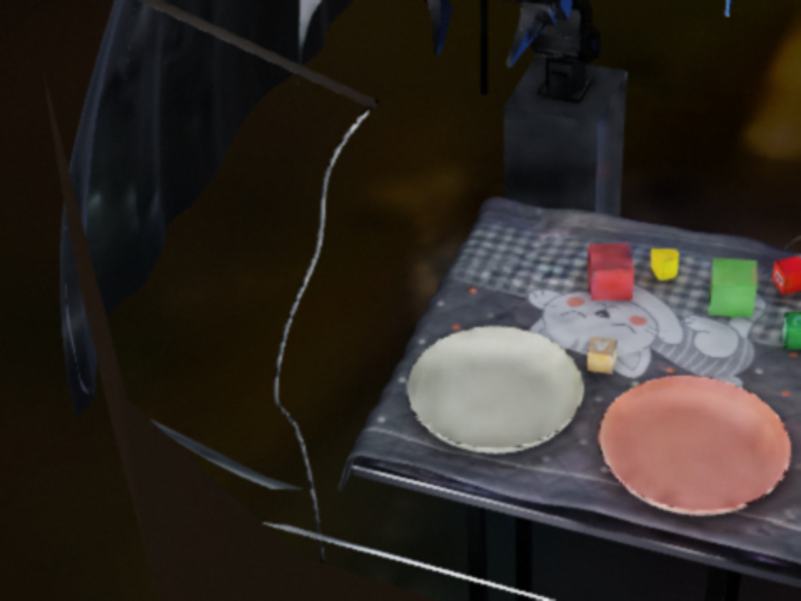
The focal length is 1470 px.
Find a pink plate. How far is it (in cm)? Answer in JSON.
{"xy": [671, 428], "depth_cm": 161.6}
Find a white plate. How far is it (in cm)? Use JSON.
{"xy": [474, 406], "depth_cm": 167.6}
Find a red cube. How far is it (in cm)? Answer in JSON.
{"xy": [606, 261], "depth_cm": 176.6}
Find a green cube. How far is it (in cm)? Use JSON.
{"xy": [736, 296], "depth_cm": 171.6}
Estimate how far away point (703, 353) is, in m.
1.70
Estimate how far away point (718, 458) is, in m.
1.58
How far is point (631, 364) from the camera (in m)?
1.70
